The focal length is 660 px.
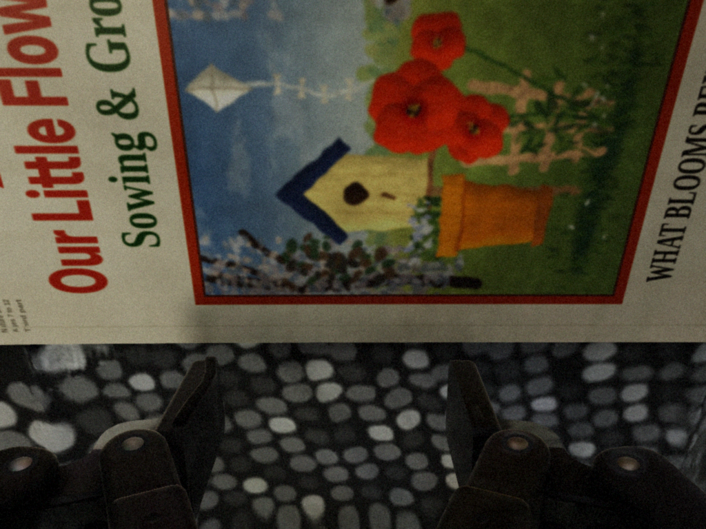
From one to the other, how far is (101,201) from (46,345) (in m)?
0.066

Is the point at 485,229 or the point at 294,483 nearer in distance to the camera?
the point at 485,229

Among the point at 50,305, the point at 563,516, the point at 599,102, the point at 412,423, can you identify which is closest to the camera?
the point at 563,516

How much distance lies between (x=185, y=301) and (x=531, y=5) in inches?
4.03

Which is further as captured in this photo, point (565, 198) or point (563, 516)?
point (565, 198)

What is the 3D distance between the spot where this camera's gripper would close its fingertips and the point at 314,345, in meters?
0.023

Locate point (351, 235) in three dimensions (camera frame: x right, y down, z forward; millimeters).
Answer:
(0, -7, 153)

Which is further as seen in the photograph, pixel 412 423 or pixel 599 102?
pixel 412 423

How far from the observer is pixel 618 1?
0.127 metres

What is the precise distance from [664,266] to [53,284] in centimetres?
14.8

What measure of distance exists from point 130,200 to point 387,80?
0.207 feet

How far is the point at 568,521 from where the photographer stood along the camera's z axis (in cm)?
11.7

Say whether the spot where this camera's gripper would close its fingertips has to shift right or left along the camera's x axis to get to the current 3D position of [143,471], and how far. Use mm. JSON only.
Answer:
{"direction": "left", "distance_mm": 31}

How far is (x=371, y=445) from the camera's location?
21.3 centimetres

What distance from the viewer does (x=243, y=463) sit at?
21.7cm

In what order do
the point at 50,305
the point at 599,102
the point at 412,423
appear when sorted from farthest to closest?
the point at 412,423
the point at 50,305
the point at 599,102

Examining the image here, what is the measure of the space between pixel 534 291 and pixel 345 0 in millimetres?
82

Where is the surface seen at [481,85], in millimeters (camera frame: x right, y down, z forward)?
(27, -37, 136)

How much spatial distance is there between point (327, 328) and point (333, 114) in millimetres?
56

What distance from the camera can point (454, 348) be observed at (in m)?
0.193

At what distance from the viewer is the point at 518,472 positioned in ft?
0.372

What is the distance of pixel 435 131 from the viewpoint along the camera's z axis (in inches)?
5.54

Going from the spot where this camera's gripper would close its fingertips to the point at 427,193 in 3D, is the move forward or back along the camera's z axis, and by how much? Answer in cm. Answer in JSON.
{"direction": "back", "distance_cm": 2.5}

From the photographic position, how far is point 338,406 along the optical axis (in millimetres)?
205

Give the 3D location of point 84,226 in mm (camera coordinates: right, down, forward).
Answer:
(-62, -9, 151)

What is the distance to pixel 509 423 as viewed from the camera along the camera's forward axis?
0.138 metres

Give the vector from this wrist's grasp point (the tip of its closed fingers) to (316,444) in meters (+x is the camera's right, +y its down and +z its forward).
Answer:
(-0.007, 0.027, 0.040)
